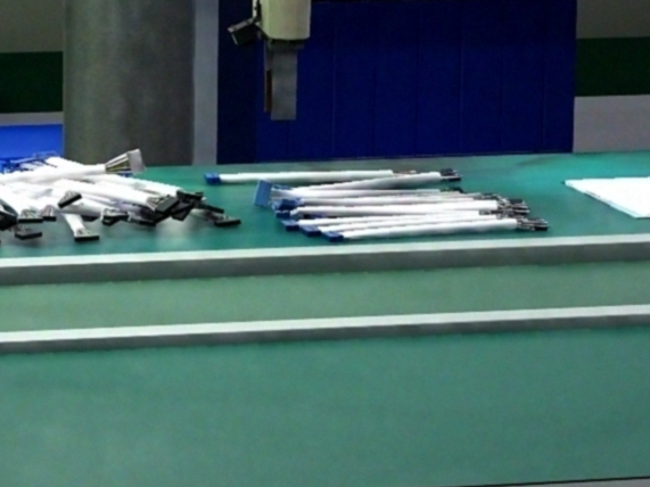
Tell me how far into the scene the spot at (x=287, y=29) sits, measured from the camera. The spot at (x=287, y=29) sits about 4.62 m away.
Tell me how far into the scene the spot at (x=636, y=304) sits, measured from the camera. The spot at (x=636, y=304) sits about 4.14 m away.
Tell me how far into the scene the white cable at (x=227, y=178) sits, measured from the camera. The white cable at (x=227, y=178) sits about 4.71 m away.
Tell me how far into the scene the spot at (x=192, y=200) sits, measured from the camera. The spot at (x=192, y=200) sits about 4.46 m away.
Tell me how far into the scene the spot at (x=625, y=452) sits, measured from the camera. The spot at (x=625, y=452) sits about 3.51 m away.
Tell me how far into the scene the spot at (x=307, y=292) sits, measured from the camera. The spot at (x=307, y=292) sits about 4.17 m away.
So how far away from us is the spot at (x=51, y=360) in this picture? The camera is 3.82 m from the spot at (x=51, y=360).
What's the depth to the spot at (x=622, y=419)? Approximately 3.63 m.
